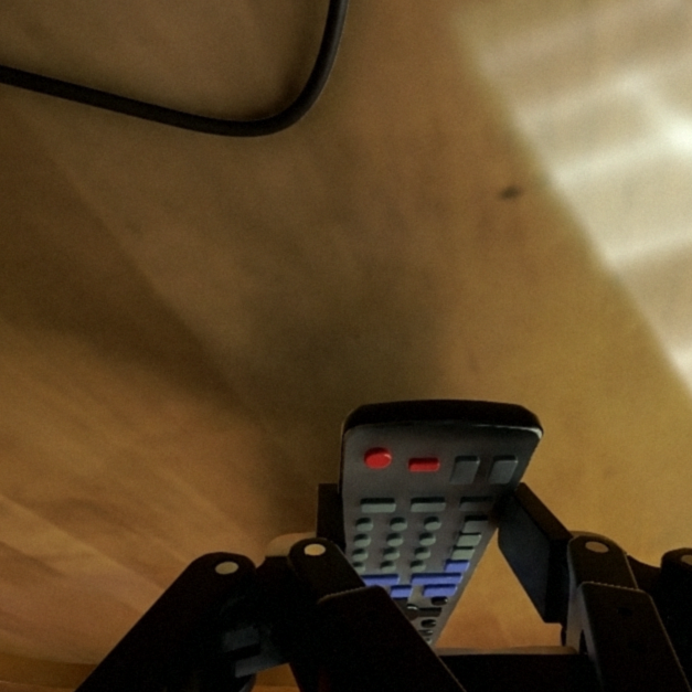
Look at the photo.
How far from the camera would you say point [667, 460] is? Maybe 211 mm.
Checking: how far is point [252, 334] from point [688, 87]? I'd say 114 mm.
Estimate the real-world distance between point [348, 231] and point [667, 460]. Best guess: 166 mm.
